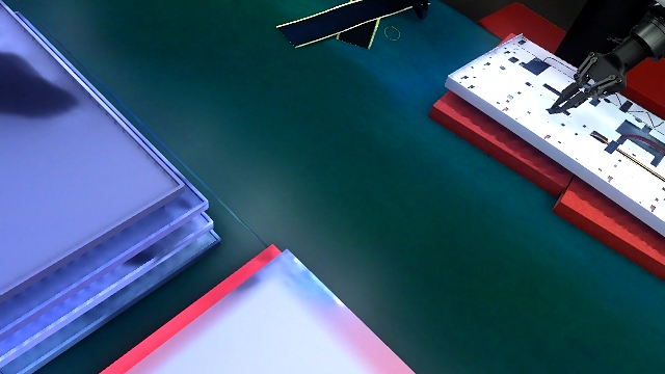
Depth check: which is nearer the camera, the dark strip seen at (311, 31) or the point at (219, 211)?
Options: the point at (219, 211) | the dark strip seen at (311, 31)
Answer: the point at (219, 211)
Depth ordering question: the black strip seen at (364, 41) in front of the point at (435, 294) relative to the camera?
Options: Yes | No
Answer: No
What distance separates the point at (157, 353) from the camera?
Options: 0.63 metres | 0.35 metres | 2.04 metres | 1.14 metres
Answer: 0.63 metres
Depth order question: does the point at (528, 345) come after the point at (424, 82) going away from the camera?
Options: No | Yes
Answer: No
